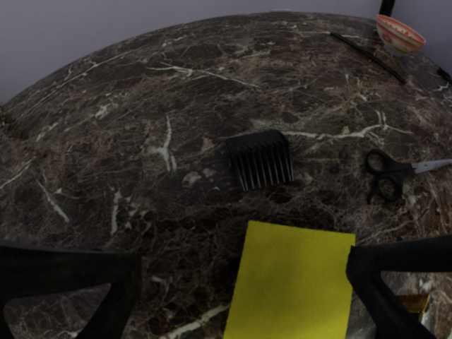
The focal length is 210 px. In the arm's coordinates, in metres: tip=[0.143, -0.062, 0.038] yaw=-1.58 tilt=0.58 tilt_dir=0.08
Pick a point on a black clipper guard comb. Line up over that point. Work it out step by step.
Black clipper guard comb: pixel (255, 145)
Where the gripper would land: (247, 277)
Error right in the image: about 0.011 m
Error up in the image: about 0.098 m
Image right, in the arm's axes = (cos(yaw), sin(yaw)) = (cos(-1.58), sin(-1.58)) = (-0.009, -1.000)
Image up, in the arm's axes = (-sin(yaw), cos(yaw)) = (1.000, -0.009)
Move = error right * image right + error up * image up = 0.011 * (-0.009, -1.000) + 0.098 * (1.000, -0.009) = (0.098, -0.012) m
Target = tip + move = (0.143, -0.062) + (0.098, -0.012) = (0.241, -0.074) m
Length of the move = sqrt(0.098^2 + (-0.012)^2) = 0.099 m
Lined up before moving (within 0.02 m)? 0.099 >= 0.02, so no
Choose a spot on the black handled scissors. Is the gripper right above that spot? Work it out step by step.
Black handled scissors: pixel (391, 164)
Where the gripper would land: (247, 277)
Error right in the image: about 0.141 m
Error up in the image: about 0.080 m
Image right, in the arm's axes = (cos(yaw), sin(yaw)) = (cos(-1.58), sin(-1.58)) = (-0.009, -1.000)
Image up, in the arm's axes = (-sin(yaw), cos(yaw)) = (1.000, -0.009)
Move = error right * image right + error up * image up = 0.141 * (-0.009, -1.000) + 0.080 * (1.000, -0.009) = (0.079, -0.142) m
Target = tip + move = (0.143, -0.062) + (0.079, -0.142) = (0.222, -0.204) m
Length of the move = sqrt(0.079^2 + (-0.142)^2) = 0.162 m
Lined up (within 0.02 m)? 0.162 >= 0.02, so no
